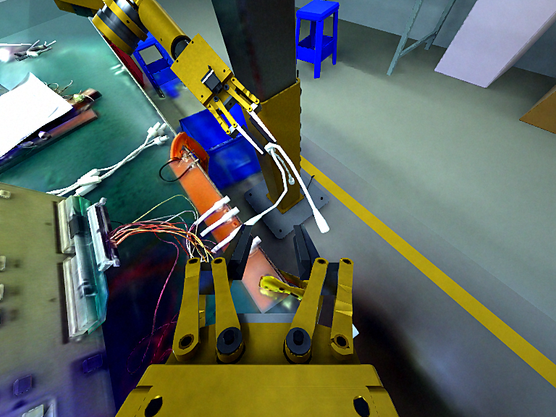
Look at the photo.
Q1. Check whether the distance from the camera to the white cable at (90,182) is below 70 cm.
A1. Yes

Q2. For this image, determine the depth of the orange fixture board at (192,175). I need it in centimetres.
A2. 38.5 cm

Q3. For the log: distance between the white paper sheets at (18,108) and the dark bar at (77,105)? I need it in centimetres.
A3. 14.3 cm

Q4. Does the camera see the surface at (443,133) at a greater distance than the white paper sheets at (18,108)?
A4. Yes

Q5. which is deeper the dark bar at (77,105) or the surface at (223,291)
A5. The dark bar at (77,105)

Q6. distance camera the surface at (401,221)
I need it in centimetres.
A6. 102.4 cm

